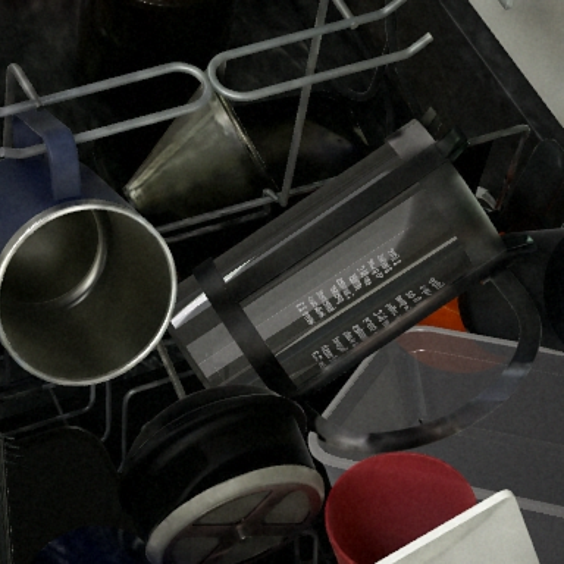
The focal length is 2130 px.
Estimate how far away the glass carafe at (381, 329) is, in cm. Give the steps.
Physical size ≈ 15.3 cm
Endpoints: (296, 204), (453, 434)
Size in the image = √((453 − 296)² + (434 − 204)²) = 278 px
Depth = focal length × physical size ÷ size in the image = 2130 × 15.3 ÷ 278 = 117.2 cm
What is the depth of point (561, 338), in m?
1.170
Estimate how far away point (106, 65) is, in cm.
142.5
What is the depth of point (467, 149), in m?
1.266
